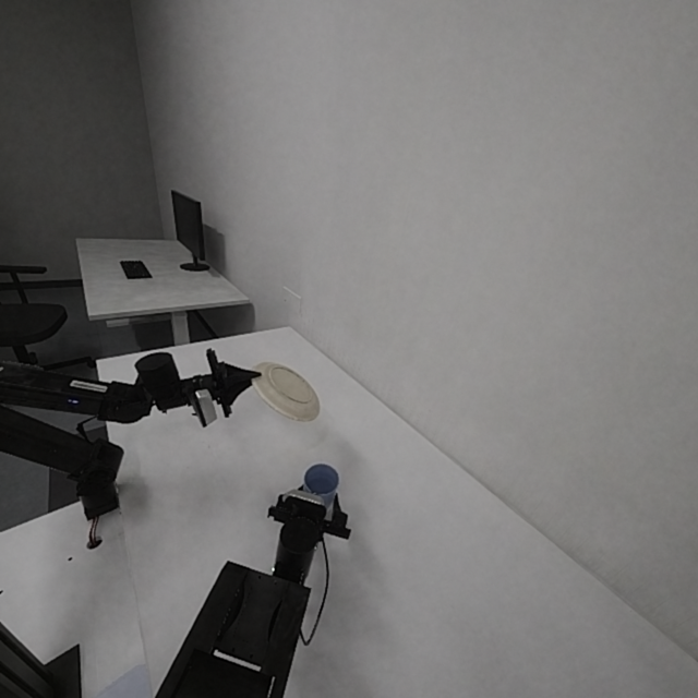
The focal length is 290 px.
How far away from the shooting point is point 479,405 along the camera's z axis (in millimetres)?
803

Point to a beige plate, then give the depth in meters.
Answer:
[285, 386], 0.673 meters

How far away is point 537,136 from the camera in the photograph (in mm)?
585

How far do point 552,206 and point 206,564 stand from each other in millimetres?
995

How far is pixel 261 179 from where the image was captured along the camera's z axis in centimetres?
146.5

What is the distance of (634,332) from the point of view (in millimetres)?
535

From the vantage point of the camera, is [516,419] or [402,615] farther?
[516,419]

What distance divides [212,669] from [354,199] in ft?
3.594

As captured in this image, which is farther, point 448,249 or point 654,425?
point 448,249

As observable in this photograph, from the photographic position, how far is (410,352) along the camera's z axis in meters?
0.951

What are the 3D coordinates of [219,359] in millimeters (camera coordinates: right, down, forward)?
(-527, 42, 1184)

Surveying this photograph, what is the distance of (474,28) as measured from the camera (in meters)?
0.629

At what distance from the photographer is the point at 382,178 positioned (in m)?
0.896

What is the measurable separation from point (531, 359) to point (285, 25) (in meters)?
1.469

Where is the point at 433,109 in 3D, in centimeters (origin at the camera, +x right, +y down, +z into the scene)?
(21.3, -60.4, 73.3)

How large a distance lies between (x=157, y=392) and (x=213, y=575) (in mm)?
368

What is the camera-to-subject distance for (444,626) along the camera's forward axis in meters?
0.546
